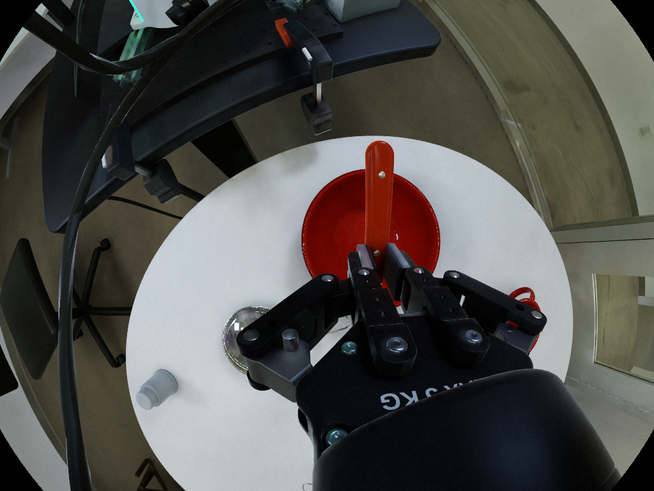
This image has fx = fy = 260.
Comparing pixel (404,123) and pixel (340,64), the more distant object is pixel (404,123).
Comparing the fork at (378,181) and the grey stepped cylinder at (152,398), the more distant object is the grey stepped cylinder.
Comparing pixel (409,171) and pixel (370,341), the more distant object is pixel (409,171).
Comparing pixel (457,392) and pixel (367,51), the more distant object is pixel (367,51).
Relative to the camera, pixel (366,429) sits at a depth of 0.040m.
